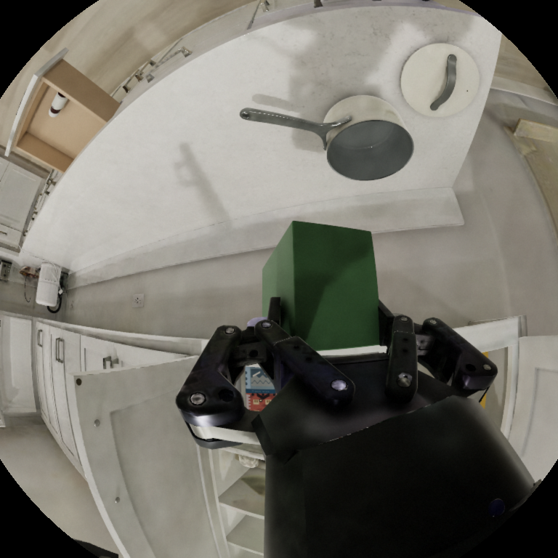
(1) Which would the camera see as farther away: point (242, 53) or point (499, 250)?
Solution: point (499, 250)
(2) How far from the camera would you say point (103, 195) is in mm? Number only.
Solution: 648
(3) Distance from camera: which is greater, the saucepan lid at (426, 89) or point (79, 406)?
Solution: saucepan lid at (426, 89)
(4) i need the depth for point (221, 530)
Measure in mm. Number only.
Solution: 384
(5) Point (159, 397) is less than 660 mm from camera, true?
Solution: Yes.
(6) Measure point (499, 250) to the saucepan lid at (426, 89), straight line. Measure in mm. Number only.
Solution: 616
(7) Is point (237, 46) more than 200 mm from where the picture was taken?
Solution: Yes.
(8) What's the distance between point (221, 530) and point (79, 406) in mm? Number only.
Solution: 687
